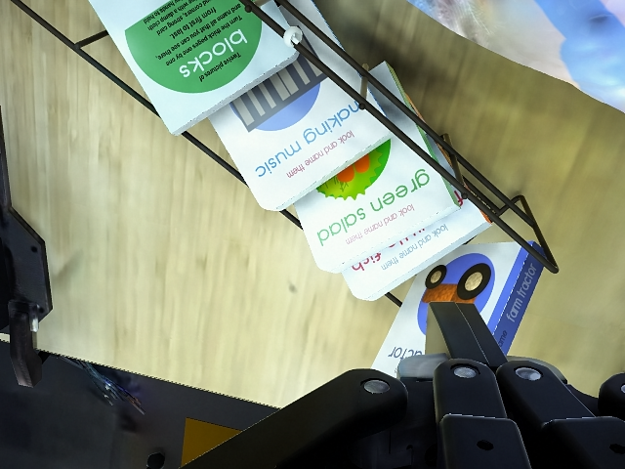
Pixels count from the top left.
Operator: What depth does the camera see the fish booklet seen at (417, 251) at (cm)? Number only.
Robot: 35.5
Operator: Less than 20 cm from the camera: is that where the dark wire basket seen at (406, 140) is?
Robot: no
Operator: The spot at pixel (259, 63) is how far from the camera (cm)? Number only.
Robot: 34.8
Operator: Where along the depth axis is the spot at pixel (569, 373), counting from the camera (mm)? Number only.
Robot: 472
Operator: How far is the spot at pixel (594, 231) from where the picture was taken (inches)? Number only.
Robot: 16.4
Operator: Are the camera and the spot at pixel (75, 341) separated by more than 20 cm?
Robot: yes
